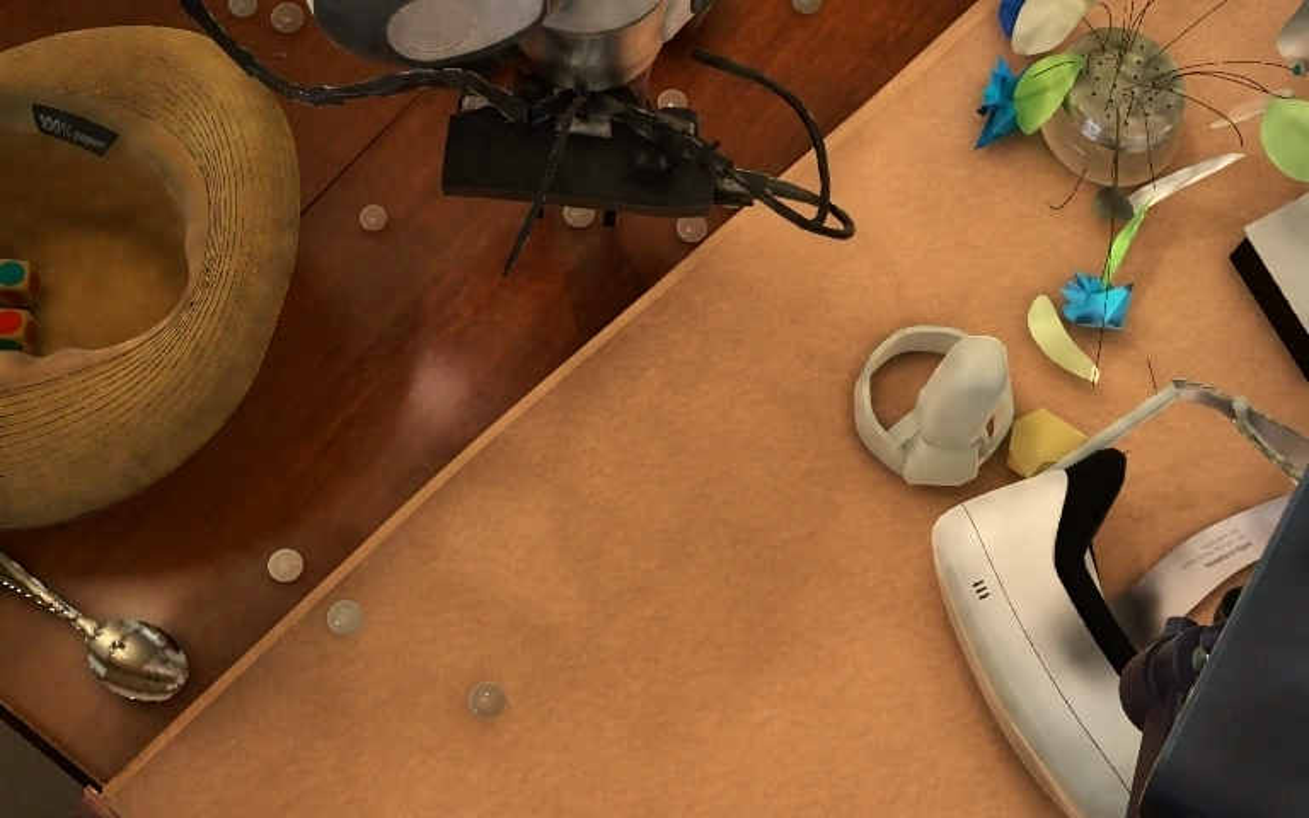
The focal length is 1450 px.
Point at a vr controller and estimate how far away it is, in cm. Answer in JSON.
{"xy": [962, 387], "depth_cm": 75.0}
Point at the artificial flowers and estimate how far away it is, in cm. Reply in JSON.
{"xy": [1095, 130], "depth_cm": 90.4}
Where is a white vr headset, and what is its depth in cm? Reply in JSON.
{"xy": [1003, 626], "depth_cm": 73.0}
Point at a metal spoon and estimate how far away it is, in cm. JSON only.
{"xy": [152, 675], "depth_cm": 78.1}
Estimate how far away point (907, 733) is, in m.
0.80
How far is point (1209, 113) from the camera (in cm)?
97.2
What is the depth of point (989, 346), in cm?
75.0
